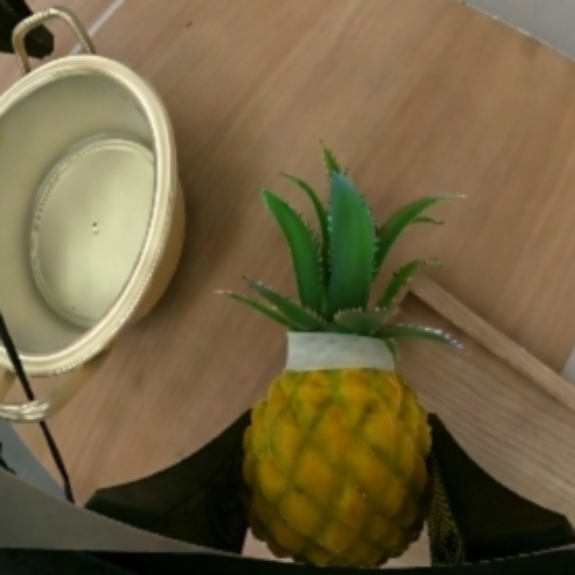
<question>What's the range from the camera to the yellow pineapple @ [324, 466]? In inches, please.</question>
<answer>~3.5 inches.</answer>
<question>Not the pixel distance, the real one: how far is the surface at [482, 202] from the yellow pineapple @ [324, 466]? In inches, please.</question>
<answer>~6.5 inches.</answer>
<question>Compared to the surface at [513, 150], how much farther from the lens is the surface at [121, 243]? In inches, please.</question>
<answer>~1.8 inches.</answer>
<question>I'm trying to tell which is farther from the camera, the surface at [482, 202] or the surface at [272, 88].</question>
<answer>The surface at [272, 88].</answer>
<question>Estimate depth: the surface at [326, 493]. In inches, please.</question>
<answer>~3.4 inches.</answer>
